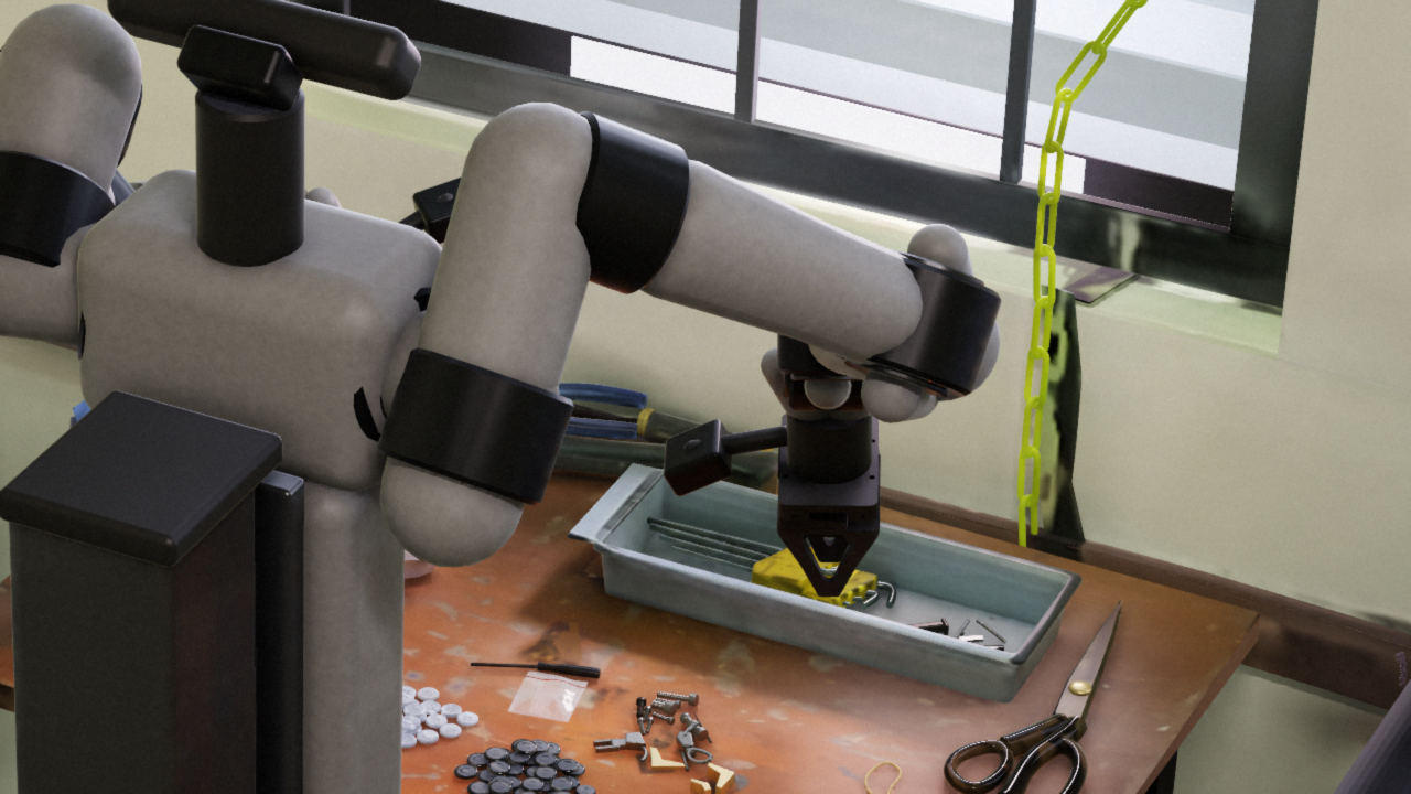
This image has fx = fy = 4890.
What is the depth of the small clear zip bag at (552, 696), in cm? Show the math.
Actual span ≈ 4.2 cm
Edges: (518, 691), (578, 701)
Apparent span = √((578 - 518)² + (701 - 691)²) = 61 px
Depth = focal length · actual span / apparent span = 4890 · 4.2 / 61 = 336.7 cm
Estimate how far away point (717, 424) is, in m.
3.251
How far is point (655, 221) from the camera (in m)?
2.677
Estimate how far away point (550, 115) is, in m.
2.672
